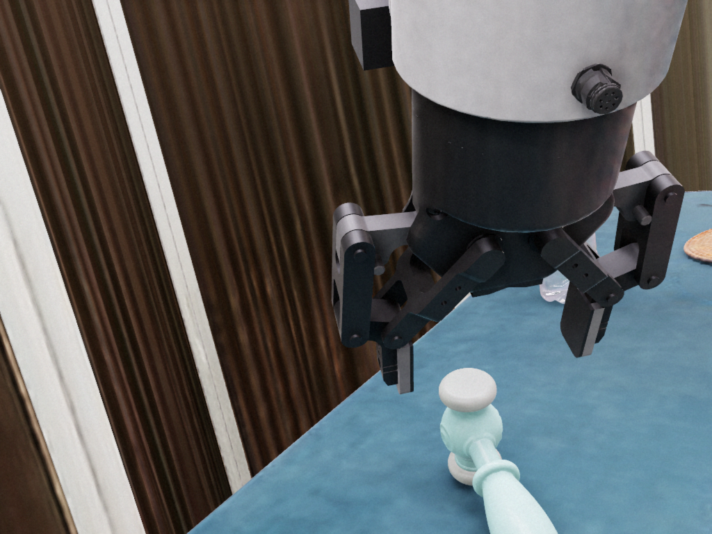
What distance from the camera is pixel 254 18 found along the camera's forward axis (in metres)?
1.101

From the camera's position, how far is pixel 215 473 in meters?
1.139

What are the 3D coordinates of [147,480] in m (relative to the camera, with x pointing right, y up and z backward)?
(-0.243, -0.249, -0.788)

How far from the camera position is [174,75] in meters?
1.080

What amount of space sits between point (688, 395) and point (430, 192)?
335 millimetres

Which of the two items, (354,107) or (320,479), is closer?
(320,479)

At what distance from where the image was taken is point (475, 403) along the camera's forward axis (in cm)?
38.8

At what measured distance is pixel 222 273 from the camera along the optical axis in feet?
3.834

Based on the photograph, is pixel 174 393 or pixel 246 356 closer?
pixel 174 393

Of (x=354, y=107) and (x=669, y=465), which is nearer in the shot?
(x=669, y=465)

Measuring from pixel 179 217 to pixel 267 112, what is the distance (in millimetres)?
228

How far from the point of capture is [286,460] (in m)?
0.499

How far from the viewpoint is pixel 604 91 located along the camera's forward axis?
0.174 meters

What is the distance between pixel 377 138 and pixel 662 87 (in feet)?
2.202

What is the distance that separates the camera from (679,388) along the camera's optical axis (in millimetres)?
487

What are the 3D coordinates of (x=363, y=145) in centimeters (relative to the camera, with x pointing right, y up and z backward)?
(1.4, 21.5, -120.1)

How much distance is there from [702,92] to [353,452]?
51.39 inches
